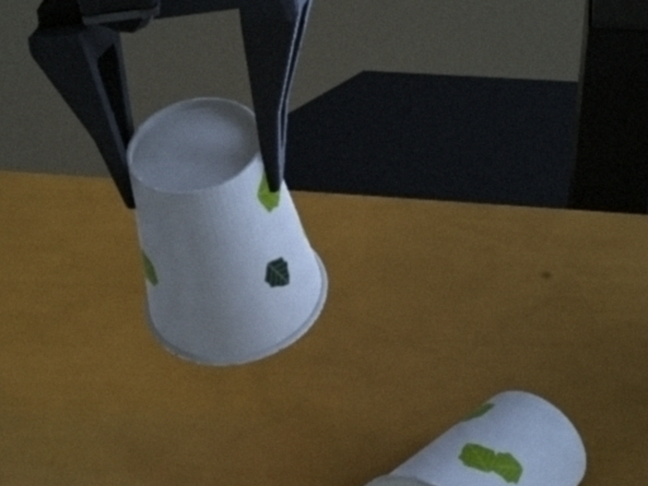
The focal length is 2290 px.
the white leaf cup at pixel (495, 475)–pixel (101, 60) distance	0.23 metres
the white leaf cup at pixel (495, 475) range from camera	0.92 metres
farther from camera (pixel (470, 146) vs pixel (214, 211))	pixel (470, 146)
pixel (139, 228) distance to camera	0.86 metres
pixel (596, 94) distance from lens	1.46 metres
